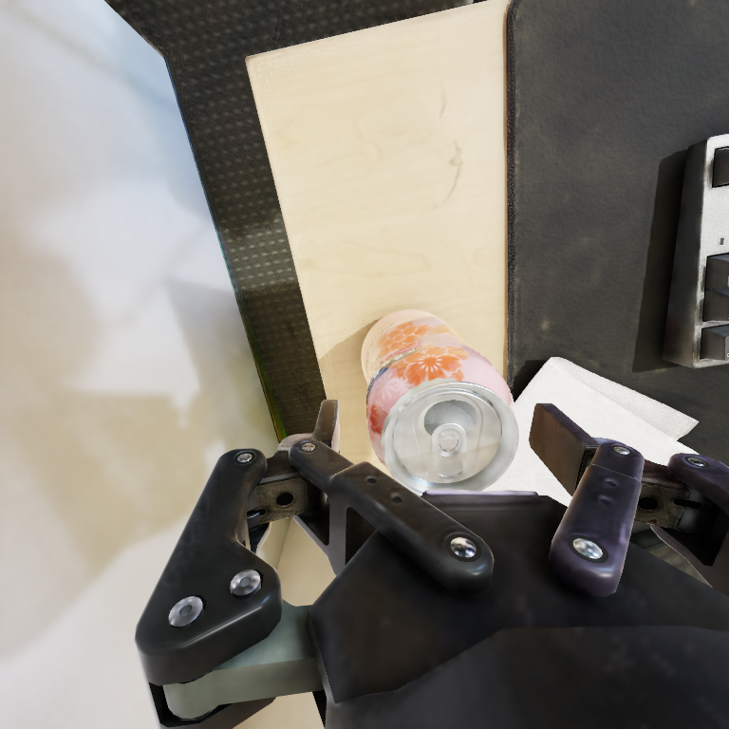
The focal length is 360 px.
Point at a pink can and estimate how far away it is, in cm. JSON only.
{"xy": [415, 361], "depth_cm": 14.5}
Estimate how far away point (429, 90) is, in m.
0.203
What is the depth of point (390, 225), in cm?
22.6
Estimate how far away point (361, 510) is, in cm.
8.5
